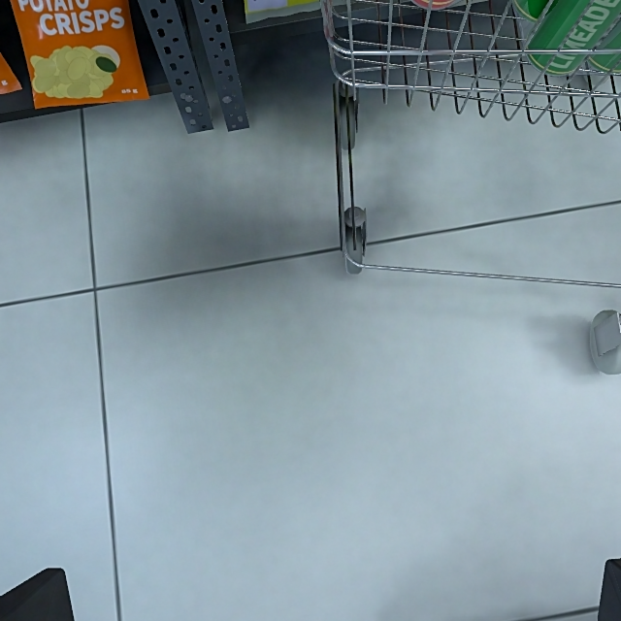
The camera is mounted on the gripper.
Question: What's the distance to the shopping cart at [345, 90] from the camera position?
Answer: It's roughly 100.7 cm from the lens.

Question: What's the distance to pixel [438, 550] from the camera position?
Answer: It's roughly 96.9 cm from the lens.

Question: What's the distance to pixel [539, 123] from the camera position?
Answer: It's roughly 117.0 cm from the lens.

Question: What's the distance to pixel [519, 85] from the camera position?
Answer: It's roughly 119.3 cm from the lens.

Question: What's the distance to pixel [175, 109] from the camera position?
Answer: It's roughly 120.1 cm from the lens.

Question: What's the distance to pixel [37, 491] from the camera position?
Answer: It's roughly 101.1 cm from the lens.

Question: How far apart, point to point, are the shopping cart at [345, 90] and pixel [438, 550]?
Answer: It's about 71.4 cm.

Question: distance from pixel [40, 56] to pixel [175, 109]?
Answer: Straight line: 26.6 cm.

